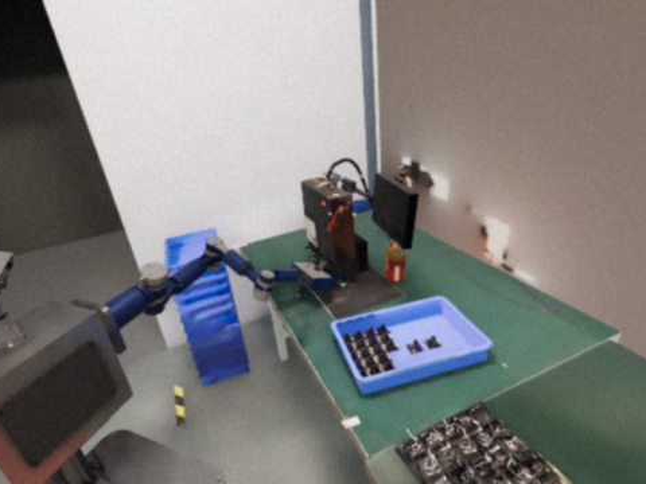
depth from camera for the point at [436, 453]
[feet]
~2.6 feet

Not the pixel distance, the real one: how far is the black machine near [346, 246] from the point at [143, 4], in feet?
~4.8 feet

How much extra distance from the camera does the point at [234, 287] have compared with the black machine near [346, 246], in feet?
~3.5 feet

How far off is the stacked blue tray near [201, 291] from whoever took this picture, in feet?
~5.9 feet

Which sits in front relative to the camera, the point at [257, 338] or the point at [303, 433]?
The point at [303, 433]

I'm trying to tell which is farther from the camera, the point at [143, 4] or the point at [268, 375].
The point at [268, 375]

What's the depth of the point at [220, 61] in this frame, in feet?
~6.1 feet

